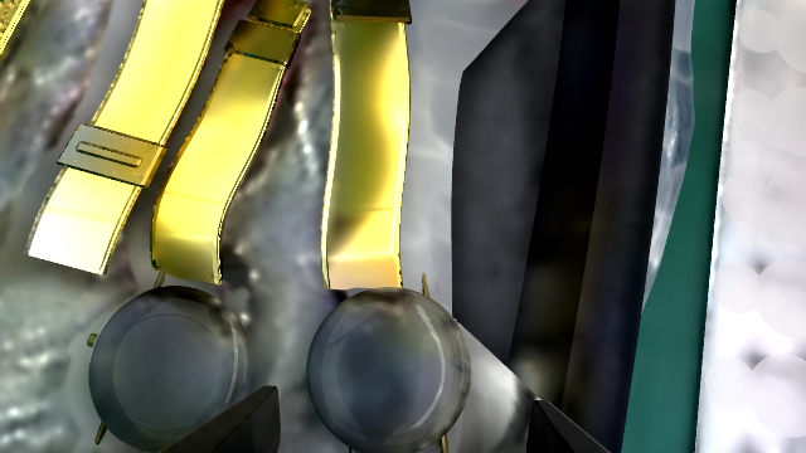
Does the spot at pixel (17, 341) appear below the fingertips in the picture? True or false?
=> False.
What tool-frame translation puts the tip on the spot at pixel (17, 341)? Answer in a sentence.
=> I can touch the spot at pixel (17, 341) with my fingertips by moving 9.5 cm left, 0.6 cm up and 1.5 cm forward.
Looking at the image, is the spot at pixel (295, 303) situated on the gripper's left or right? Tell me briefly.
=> The spot at pixel (295, 303) lies to the gripper's left.
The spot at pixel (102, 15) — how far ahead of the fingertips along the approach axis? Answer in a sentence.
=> The remaining forward travel before the fingers are even with the spot at pixel (102, 15) is 5.9 cm.
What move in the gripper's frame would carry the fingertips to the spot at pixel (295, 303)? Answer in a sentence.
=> It's 2.7 cm left, 1.5 cm up and 2.1 cm forward in the gripper's frame.
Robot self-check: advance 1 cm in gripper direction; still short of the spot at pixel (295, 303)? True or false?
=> true
